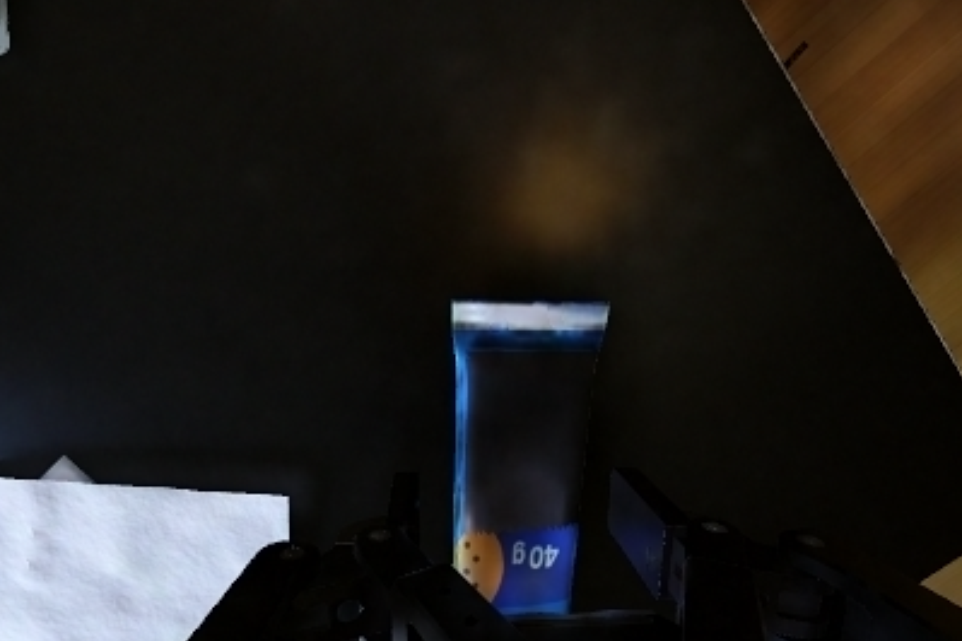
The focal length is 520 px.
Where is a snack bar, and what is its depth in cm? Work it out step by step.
Pixel: (536, 516)
Edges: (456, 455), (585, 458)
Span in pixels = sqrt((585 - 456)**2 + (458 - 455)**2) = 129 px
Physical span ~ 4.2 cm
Depth = focal length * physical span / span in pixels = 520 * 4.2 / 129 = 16.9 cm
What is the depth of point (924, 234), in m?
0.90
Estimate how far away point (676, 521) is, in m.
0.13
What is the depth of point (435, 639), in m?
0.08
